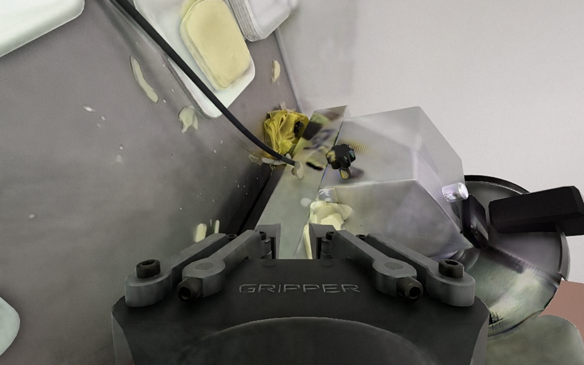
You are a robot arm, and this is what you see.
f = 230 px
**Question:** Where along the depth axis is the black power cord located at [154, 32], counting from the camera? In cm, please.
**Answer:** 22.2

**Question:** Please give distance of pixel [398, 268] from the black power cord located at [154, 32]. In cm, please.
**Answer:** 28.0

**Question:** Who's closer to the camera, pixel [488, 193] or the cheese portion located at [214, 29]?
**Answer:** cheese portion located at [214, 29]

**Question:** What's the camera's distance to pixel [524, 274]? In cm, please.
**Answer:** 29.1

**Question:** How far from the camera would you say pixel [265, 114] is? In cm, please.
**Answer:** 44.2

